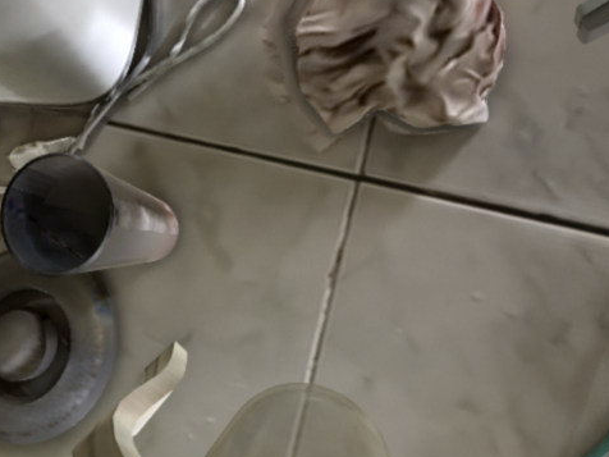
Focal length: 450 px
(1) Between the metallic cup at pixel (40, 229) and the dark lid at pixel (41, 330), how far is it (cm)?
Solution: About 10 cm apart.
(2) Now determine: the metallic cup at pixel (40, 229) or pixel (439, 115), which is farther from the camera?
Solution: Farther: pixel (439, 115)
(3) What's the camera depth reading for the crumpled rag at pixel (343, 30) (cm)?
Solution: About 29 cm.
